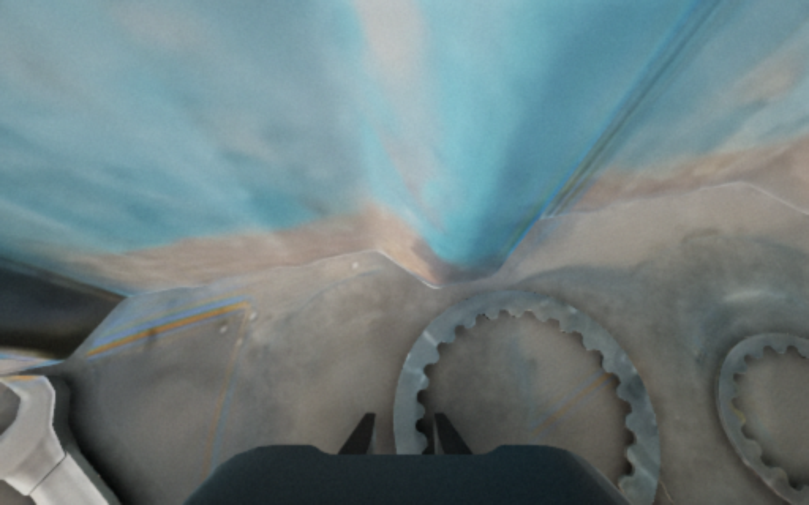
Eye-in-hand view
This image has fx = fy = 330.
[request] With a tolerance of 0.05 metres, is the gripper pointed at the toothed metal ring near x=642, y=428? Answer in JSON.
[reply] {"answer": false}
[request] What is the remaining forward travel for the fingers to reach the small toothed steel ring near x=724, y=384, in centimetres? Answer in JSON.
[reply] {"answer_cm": 1.8}
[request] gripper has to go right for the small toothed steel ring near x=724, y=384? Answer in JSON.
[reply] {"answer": true}
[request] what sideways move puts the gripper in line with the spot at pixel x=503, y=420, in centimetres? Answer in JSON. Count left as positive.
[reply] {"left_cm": -4.5}
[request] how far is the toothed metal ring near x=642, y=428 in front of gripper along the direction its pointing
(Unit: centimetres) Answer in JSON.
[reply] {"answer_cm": 0.7}
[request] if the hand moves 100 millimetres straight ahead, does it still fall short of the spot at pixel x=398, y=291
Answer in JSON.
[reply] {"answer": false}
